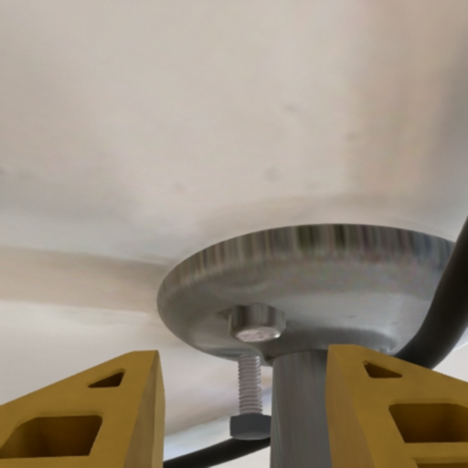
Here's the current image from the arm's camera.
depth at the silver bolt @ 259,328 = 11 centimeters.
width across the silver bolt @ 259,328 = 1 centimeter.
